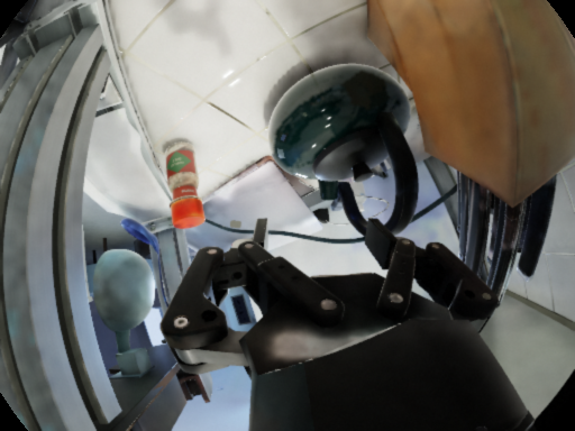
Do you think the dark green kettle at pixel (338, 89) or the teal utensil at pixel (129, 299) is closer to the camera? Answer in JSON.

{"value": "teal utensil"}

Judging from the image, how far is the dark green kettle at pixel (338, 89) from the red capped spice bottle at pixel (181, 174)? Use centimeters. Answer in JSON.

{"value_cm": 21.0}

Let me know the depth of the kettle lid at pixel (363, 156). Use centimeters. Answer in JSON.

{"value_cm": 26.6}

